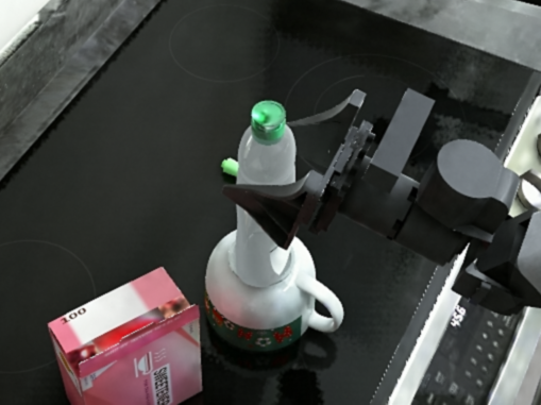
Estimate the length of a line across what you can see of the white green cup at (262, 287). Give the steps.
Real size ≈ 12.4 cm
Edges: (205, 306), (314, 271)
Size in pixels = √((314 − 205)² + (306 − 271)²) = 114 px
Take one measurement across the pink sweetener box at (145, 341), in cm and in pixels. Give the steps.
Real size ≈ 13.8 cm
Edges: (59, 365), (199, 327)
Size in pixels = √((199 − 59)² + (365 − 327)²) = 145 px
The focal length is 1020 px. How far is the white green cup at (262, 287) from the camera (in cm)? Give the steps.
Distance = focal length × real size ÷ size in pixels = 1020 × 12.4 ÷ 114 = 110.9 cm
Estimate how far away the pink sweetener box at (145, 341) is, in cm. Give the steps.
Distance = focal length × real size ÷ size in pixels = 1020 × 13.8 ÷ 145 = 97.1 cm
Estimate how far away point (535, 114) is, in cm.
131.4
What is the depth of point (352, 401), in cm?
105.4
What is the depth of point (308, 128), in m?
0.950
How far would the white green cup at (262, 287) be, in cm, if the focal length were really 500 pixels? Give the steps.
Distance = focal length × real size ÷ size in pixels = 500 × 12.4 ÷ 114 = 54.4 cm
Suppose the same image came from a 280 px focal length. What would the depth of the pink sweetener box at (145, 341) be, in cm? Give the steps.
Distance = focal length × real size ÷ size in pixels = 280 × 13.8 ÷ 145 = 26.6 cm
